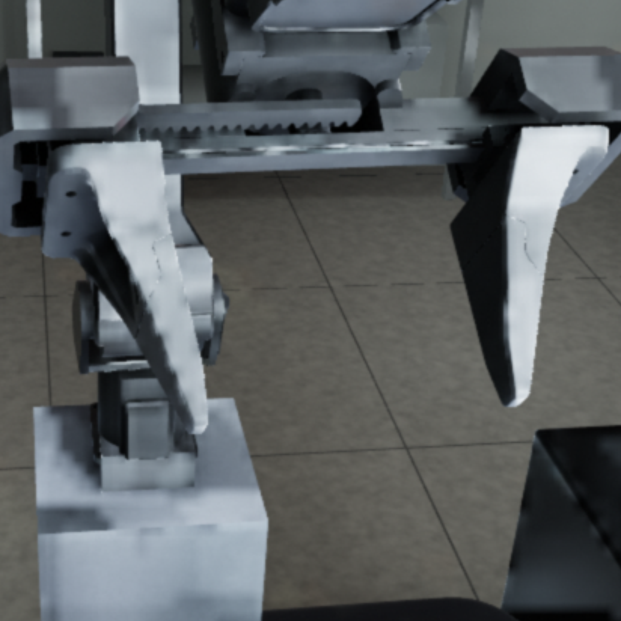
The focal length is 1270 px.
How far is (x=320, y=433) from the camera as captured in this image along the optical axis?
7.229 ft

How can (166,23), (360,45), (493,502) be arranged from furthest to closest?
(493,502), (166,23), (360,45)

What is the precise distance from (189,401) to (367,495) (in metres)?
1.757

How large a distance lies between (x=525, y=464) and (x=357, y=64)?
6.145 ft

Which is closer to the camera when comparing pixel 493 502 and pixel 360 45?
pixel 360 45

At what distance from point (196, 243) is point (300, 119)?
364mm

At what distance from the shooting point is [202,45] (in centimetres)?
37.5

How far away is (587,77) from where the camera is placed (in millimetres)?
365

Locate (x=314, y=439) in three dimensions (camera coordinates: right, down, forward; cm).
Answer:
(0.6, 22.2, 218.5)

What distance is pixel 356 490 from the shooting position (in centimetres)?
206.5

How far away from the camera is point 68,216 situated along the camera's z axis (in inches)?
13.63

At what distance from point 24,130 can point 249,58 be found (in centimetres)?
6.6

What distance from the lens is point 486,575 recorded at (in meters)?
1.905

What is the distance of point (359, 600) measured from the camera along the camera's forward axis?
1.830 m

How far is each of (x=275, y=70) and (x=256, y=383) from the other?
1.991m

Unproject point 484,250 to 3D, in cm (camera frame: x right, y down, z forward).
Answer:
(5.1, -1.7, 37.6)

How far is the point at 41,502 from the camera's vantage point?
771 mm

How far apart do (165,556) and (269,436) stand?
1.413m

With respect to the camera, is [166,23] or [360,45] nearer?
[360,45]

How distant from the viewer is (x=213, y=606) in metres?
0.798

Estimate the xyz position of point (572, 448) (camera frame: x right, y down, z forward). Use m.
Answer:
(0.297, 0.157, 1.463)

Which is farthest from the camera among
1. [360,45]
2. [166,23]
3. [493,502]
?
[493,502]
